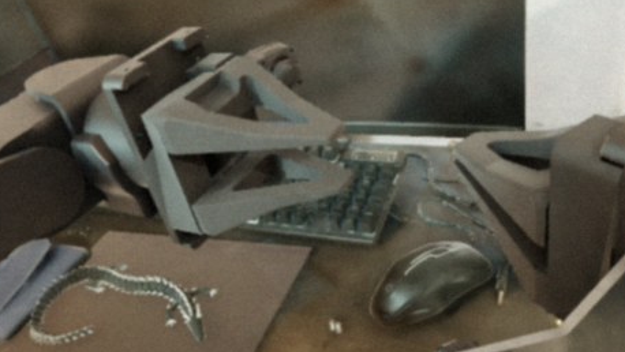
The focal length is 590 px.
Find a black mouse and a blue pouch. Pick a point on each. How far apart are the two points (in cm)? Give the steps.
Black mouse: at (434, 280), depth ~ 52.8 cm
Blue pouch: at (22, 288), depth ~ 67.9 cm
Difference across the image ~ 44.1 cm
Depth difference = 67.9 - 52.8 = 15.1 cm
Distance = sqrt(difference across the image**2 + depth difference**2) = sqrt(44.1**2 + 15.1**2) = 46.6 cm
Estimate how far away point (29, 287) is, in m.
0.680
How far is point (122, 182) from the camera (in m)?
0.319
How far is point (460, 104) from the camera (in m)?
0.577
